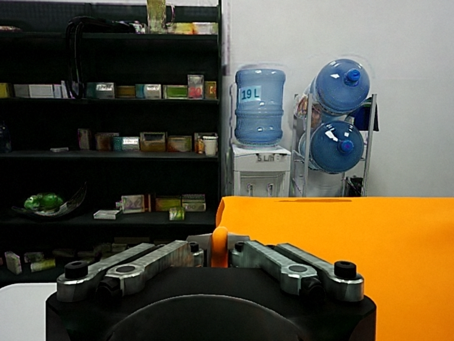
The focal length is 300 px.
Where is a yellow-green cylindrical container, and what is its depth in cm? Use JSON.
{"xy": [158, 17], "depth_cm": 143.3}
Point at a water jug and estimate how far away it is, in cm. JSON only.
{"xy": [334, 141], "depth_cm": 151.7}
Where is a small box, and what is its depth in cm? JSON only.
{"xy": [197, 84], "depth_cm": 164.1}
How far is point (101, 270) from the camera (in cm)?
9.0
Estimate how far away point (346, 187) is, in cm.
187.1
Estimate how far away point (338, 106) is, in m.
1.476
